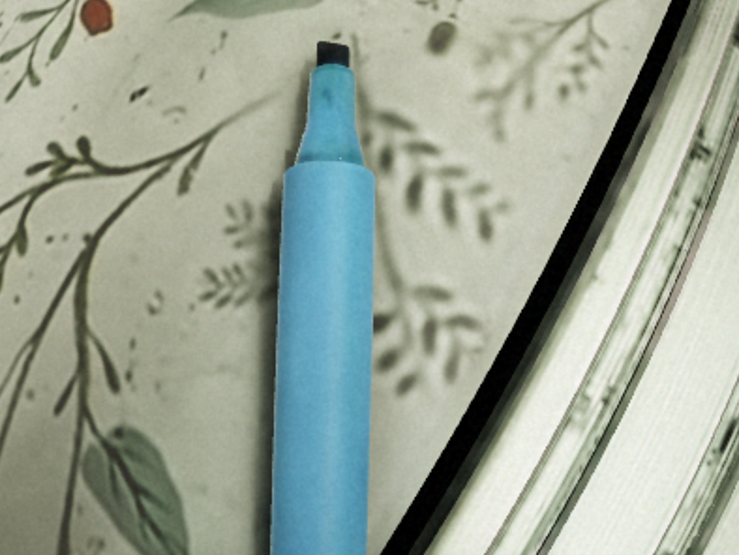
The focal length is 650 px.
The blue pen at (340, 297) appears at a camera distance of 96 millimetres.
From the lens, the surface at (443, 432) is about 108 millimetres away.
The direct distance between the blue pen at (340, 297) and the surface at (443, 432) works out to 31 millimetres.
